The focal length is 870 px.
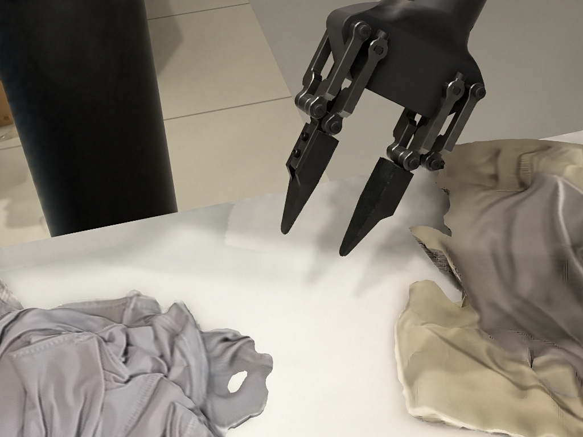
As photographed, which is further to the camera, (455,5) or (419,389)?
(419,389)

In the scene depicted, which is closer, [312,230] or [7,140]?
[312,230]

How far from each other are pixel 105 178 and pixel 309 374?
307mm

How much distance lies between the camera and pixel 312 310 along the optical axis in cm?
58.1

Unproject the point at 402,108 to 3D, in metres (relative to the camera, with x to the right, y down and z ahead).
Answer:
(0.264, -0.260, 2.062)

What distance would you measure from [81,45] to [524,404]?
16.21 inches

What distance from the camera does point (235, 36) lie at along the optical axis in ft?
7.479

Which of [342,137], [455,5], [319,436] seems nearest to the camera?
[455,5]

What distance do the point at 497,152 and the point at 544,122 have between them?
57.28 inches

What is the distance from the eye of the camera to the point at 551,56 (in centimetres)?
219.9

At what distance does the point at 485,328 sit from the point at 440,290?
3.8 cm

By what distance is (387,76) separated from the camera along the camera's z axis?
0.454m

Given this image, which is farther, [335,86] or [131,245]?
[131,245]

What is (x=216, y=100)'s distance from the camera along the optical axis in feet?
6.871

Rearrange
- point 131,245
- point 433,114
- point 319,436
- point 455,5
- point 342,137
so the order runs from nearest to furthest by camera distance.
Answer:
point 455,5 < point 433,114 < point 319,436 < point 131,245 < point 342,137

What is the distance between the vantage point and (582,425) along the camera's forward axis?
0.513 metres

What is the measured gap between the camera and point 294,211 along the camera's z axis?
0.470 meters

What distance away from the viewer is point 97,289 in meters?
0.597

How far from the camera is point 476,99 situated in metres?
0.469

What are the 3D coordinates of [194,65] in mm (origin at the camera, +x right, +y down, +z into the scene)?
(-245, -388, 2195)

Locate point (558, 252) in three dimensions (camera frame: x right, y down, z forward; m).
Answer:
(0.173, 0.022, 0.564)

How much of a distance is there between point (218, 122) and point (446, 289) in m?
1.497

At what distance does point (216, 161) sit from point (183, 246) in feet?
4.366
